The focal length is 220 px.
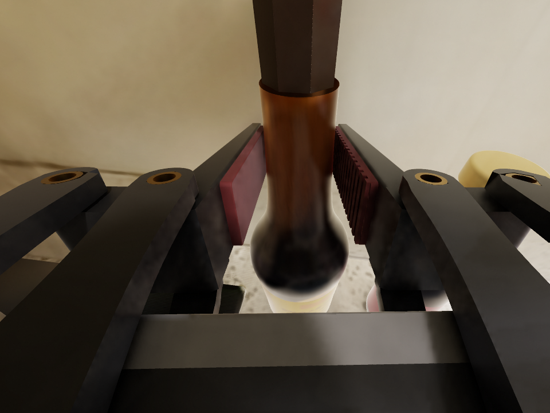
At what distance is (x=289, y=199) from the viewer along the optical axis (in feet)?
0.349

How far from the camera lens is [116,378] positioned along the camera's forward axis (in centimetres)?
2.0

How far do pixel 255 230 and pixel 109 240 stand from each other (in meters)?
0.125

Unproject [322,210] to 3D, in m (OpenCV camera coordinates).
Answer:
(0.027, 0.002, 0.114)

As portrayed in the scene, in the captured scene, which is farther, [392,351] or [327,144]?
[327,144]

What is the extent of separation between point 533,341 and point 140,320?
0.120 ft

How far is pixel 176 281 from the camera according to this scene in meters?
0.055

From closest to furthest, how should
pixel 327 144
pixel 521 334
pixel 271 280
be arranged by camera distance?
pixel 521 334
pixel 327 144
pixel 271 280

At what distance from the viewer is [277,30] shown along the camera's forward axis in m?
0.063

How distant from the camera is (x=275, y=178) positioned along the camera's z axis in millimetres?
103

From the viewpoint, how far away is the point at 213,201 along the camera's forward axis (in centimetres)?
5.4

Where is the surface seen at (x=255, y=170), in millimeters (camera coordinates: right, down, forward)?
(-6, -14, 86)

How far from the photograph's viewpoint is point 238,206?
0.063m

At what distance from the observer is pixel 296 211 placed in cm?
11.0

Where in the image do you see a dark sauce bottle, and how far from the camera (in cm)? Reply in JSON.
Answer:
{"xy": [291, 37], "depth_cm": 6.3}

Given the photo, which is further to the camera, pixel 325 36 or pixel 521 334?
pixel 325 36

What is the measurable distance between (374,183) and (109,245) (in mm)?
52
